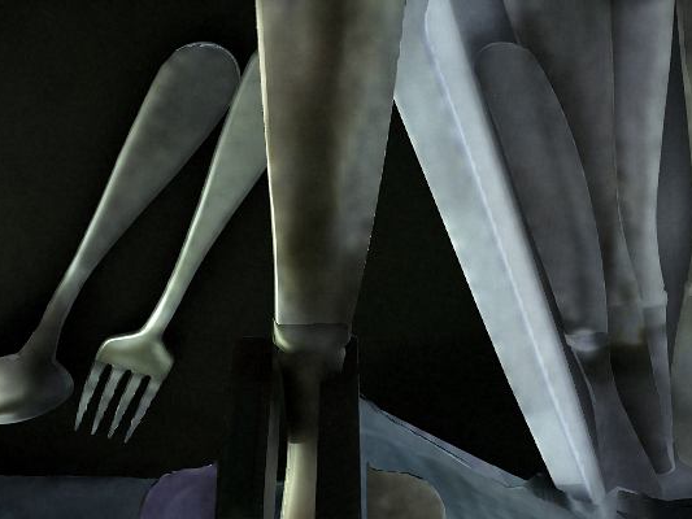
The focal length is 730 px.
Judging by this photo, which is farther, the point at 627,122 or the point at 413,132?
the point at 627,122

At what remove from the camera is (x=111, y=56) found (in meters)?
0.169

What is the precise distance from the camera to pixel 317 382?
12.1cm

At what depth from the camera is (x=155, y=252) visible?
21.1cm

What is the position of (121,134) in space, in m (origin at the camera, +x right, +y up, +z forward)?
(-0.057, 0.032, 0.184)

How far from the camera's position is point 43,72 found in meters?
0.171

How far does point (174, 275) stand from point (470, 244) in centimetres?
9.5

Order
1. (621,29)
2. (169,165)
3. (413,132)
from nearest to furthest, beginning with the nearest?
(413,132) → (621,29) → (169,165)

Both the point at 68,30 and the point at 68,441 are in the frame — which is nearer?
the point at 68,30

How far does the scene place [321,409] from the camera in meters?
0.117

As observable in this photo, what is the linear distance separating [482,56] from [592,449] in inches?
6.94

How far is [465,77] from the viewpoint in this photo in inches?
6.12

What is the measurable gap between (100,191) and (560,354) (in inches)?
5.81

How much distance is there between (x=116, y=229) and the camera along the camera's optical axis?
0.645 ft

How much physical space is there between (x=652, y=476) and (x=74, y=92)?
240 millimetres

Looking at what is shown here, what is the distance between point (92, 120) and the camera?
181 millimetres

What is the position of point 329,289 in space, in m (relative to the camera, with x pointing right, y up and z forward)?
(-0.003, -0.005, 0.109)
